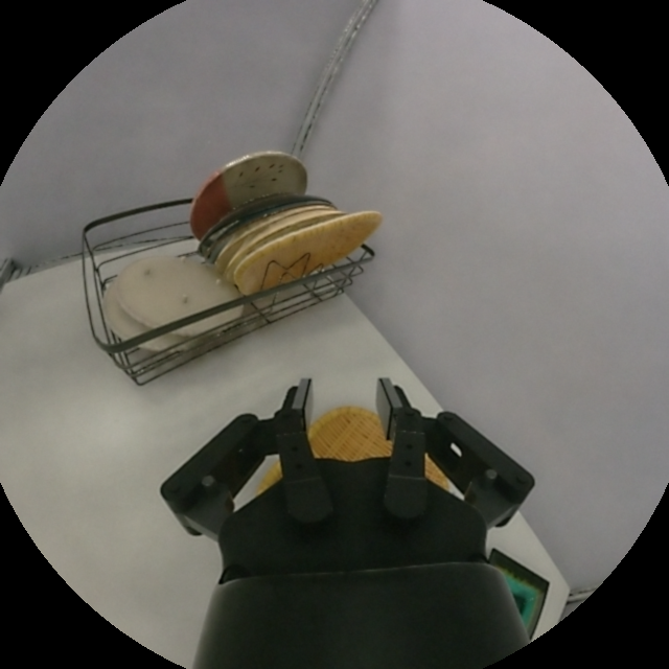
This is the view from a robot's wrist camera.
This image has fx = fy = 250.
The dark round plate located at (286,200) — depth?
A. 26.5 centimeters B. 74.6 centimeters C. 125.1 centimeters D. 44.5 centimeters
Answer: A
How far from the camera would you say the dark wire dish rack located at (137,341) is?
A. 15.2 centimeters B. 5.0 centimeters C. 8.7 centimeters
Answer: A
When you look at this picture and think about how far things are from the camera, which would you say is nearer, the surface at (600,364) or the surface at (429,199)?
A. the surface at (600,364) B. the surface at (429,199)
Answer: A
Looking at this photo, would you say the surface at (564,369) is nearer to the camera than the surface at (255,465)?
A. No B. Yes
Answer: A
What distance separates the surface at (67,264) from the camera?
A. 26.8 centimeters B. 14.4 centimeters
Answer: A
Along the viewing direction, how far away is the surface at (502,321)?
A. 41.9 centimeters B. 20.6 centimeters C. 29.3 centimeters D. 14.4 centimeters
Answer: C
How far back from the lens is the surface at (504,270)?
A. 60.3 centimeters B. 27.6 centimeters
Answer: B
